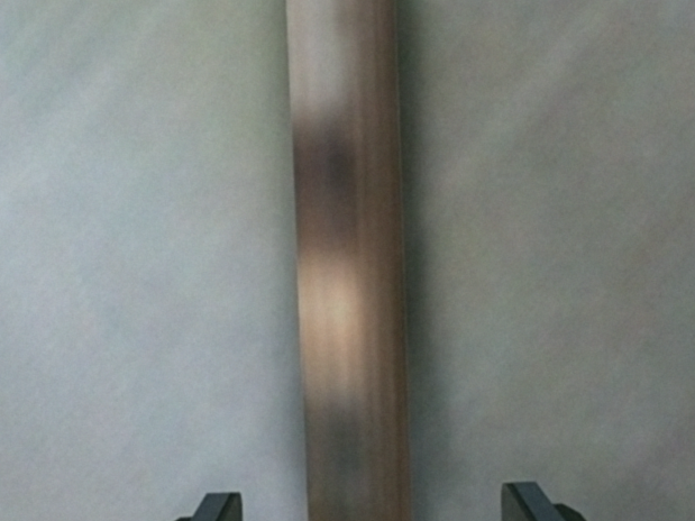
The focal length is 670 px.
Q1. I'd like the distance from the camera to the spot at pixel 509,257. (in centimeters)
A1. Approximately 18.2 cm

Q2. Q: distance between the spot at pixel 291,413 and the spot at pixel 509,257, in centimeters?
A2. Approximately 7.4 cm

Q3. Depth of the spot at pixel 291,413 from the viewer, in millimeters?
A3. Approximately 185 mm

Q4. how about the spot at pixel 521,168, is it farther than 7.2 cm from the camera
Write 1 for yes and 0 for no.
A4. 1

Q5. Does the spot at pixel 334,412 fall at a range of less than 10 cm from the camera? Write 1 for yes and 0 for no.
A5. 0

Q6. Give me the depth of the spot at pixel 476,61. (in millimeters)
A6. Approximately 179 mm

